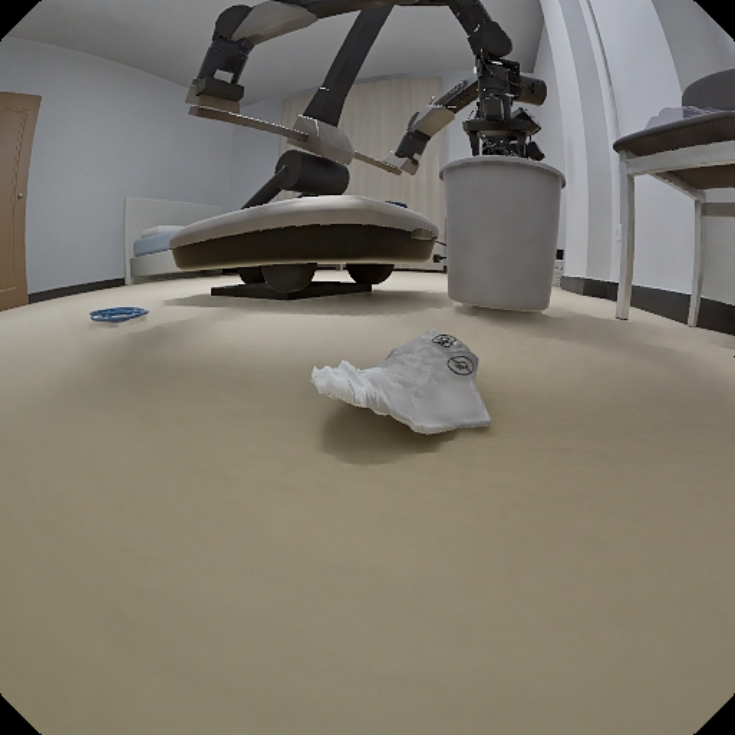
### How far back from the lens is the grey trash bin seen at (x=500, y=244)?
approximately 0.454 m

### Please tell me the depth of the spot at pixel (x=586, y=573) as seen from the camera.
approximately 0.067 m

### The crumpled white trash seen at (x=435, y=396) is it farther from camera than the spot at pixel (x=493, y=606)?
yes

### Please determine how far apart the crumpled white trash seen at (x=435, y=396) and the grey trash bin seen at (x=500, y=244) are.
approximately 0.386 m

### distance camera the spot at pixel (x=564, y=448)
approximately 0.131 m

